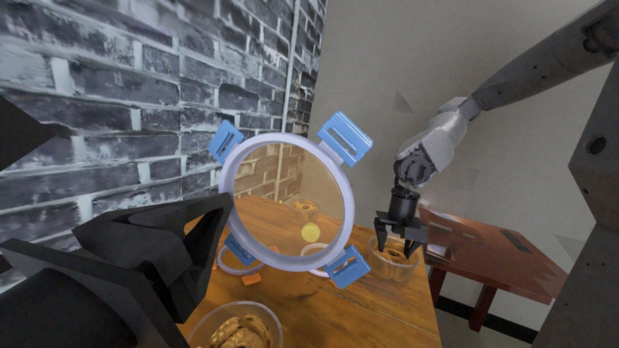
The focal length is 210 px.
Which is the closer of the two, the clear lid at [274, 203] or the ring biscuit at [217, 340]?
the clear lid
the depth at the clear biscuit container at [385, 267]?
0.460 m
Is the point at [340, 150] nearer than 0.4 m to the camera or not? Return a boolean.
true
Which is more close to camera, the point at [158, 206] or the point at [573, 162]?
the point at [158, 206]
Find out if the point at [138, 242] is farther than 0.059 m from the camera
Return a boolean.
true
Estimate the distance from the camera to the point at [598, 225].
0.309 m
